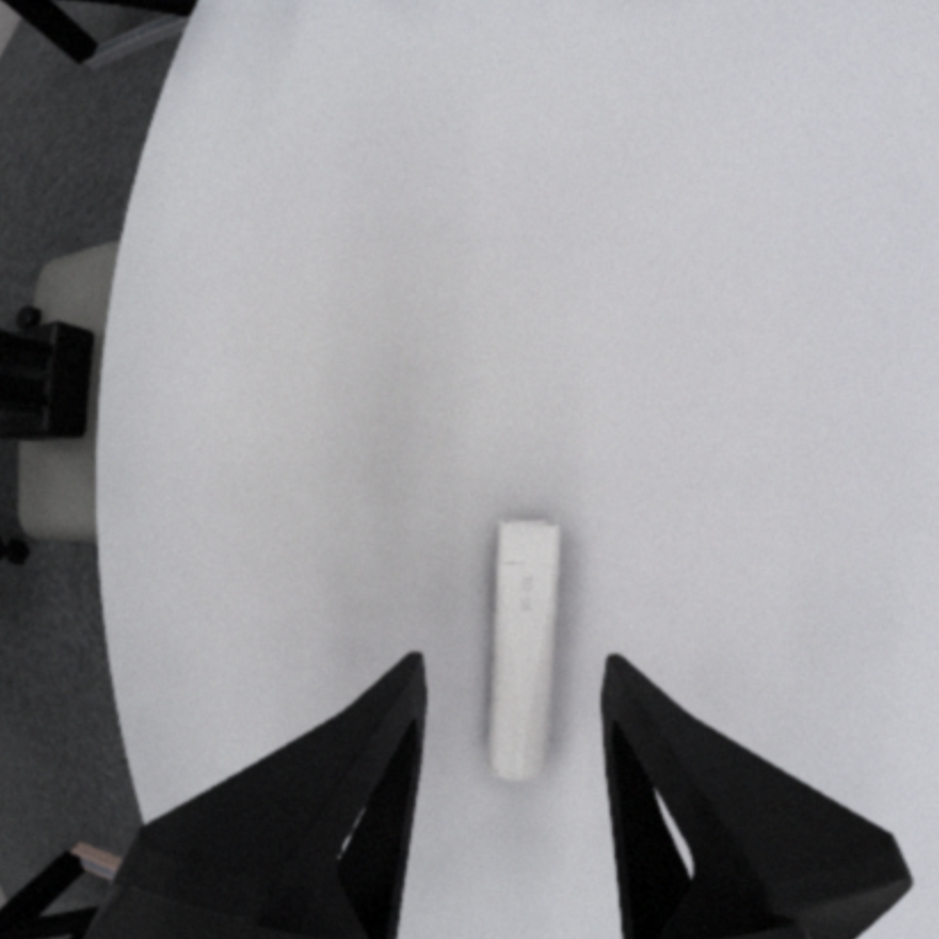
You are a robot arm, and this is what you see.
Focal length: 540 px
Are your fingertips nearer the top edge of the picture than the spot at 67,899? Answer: Yes.
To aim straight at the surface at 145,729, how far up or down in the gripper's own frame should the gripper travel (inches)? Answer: 3.5 inches down in the tool frame.
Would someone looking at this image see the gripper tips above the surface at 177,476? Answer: No.
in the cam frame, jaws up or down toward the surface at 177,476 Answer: Up.
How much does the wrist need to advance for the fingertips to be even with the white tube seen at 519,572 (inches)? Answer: 2.1 inches in the pointing direction.
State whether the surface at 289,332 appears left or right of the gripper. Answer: The answer is left.
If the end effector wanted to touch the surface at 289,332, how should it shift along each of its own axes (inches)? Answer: You'd move 3.3 inches left, 2.6 inches up and 4.1 inches forward.
